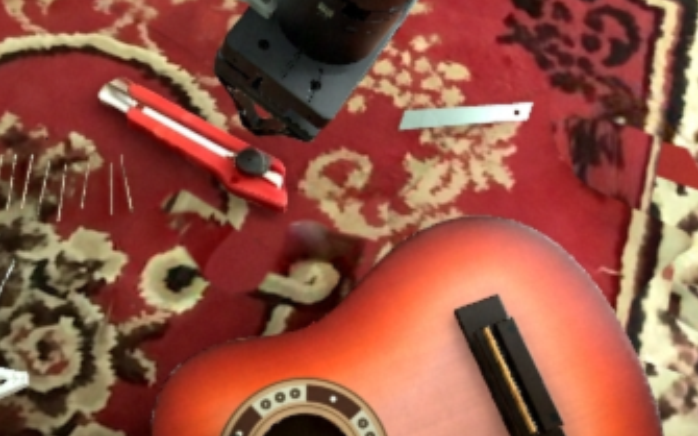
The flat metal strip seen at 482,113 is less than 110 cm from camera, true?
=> Yes.
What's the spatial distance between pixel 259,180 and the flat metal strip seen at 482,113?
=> 16.9 cm.
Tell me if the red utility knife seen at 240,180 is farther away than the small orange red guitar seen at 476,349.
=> Yes.
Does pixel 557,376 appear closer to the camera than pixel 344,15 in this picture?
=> No.
